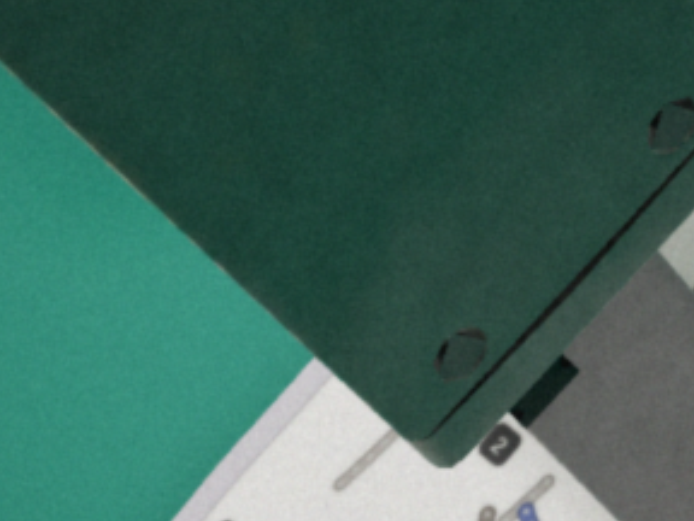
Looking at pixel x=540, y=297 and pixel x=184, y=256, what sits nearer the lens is pixel x=540, y=297.
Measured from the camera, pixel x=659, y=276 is 41 centimeters away.
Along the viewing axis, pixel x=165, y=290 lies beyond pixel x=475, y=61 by 27 centimeters.
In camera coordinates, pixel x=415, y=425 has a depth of 33 centimeters.
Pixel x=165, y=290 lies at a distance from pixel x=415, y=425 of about 25 centimeters.
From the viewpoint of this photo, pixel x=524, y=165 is 32 centimeters away.
